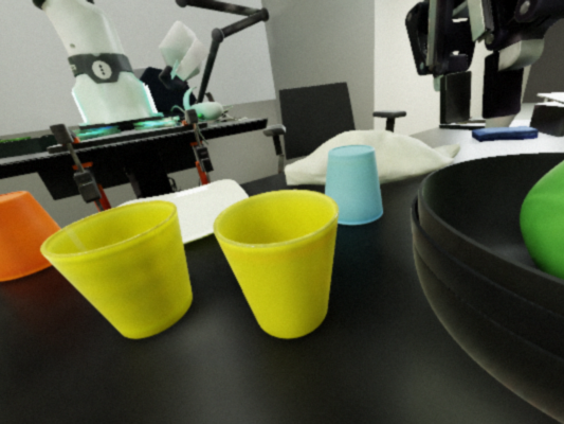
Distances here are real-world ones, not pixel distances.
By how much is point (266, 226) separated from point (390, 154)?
10.77 inches

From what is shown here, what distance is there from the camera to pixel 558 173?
0.106 meters

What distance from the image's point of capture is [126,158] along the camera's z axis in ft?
1.876

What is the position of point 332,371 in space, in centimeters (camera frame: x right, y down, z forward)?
(3.0, 9.3, 14.0)

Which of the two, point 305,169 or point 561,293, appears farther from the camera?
point 305,169

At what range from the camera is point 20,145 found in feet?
1.784

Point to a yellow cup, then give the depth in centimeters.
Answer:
(275, 230), 19.5 centimeters

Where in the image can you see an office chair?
[328,115]

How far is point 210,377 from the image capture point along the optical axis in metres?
0.149

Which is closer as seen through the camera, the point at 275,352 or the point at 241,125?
the point at 275,352

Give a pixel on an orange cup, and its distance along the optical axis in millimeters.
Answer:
[19, 223], 285 millimeters

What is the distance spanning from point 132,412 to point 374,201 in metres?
0.269

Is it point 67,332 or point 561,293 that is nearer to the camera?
point 561,293

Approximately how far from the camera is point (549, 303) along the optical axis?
0.069 meters

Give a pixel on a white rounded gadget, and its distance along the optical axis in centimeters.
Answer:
[203,112], 67.4 centimeters

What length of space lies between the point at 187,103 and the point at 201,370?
2.282ft

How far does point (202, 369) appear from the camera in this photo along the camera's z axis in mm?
155

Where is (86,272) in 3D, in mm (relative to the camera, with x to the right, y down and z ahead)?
(-111, 35, 146)

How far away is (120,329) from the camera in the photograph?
0.179 meters

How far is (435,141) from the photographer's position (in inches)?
24.32

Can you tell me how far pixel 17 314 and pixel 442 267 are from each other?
342 mm
